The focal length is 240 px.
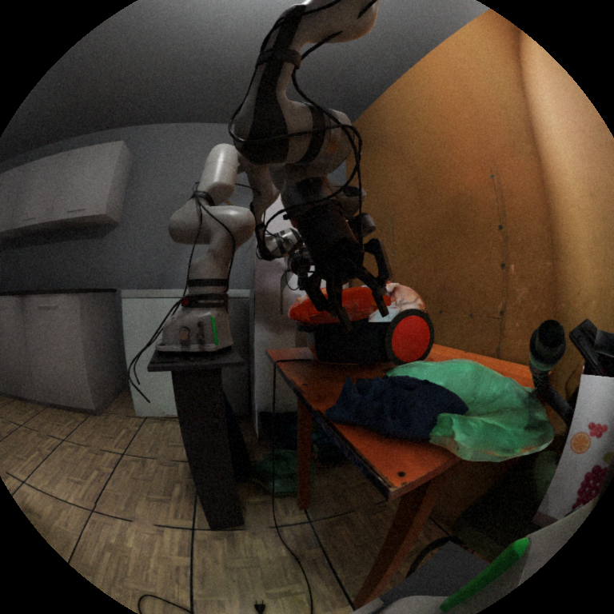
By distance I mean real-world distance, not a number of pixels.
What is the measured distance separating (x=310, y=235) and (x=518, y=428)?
390 millimetres

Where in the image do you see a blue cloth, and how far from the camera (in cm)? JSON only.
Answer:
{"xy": [414, 420], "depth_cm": 24.5}

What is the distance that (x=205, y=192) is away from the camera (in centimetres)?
57.5

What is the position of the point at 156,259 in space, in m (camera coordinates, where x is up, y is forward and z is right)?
(0.389, 1.687, -1.233)

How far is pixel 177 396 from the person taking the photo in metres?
0.529

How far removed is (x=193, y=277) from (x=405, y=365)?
1.818 feet

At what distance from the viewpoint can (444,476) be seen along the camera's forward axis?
9.06 inches

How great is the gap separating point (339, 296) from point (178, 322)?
1.364 ft

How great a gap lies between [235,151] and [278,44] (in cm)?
54.5

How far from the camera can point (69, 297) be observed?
98.3 centimetres

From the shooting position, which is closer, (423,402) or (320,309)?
(423,402)

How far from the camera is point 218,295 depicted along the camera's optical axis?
1.951 feet

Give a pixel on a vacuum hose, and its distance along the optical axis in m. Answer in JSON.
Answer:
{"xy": [545, 360], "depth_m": 0.193}

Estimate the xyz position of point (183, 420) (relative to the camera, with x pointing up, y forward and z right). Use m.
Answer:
(-0.304, 0.537, -0.329)

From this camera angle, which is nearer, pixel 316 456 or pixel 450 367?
pixel 450 367

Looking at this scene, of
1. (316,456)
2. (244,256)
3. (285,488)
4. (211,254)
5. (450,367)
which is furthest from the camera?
(244,256)

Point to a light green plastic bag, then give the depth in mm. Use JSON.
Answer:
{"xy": [498, 429], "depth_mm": 200}

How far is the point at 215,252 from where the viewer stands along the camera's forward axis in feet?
1.891

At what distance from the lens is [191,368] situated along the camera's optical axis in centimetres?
50.3

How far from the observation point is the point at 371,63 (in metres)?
1.018
